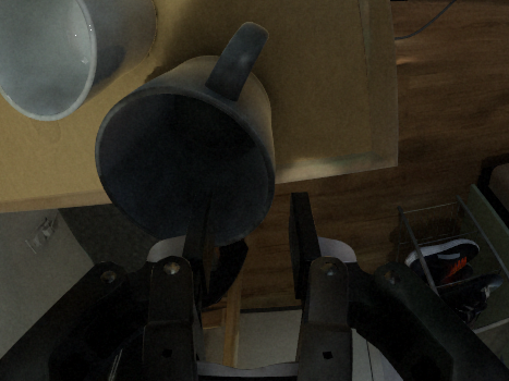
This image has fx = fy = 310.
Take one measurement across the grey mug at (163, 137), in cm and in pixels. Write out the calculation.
Actual size ≈ 8.3 cm
Opposite edges: (95, 141), (272, 132)
Apparent size = √((272 − 95)² + (141 − 132)²) = 177 px
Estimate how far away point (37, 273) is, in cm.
74.7
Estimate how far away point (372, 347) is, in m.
1.232
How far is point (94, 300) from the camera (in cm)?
7.1
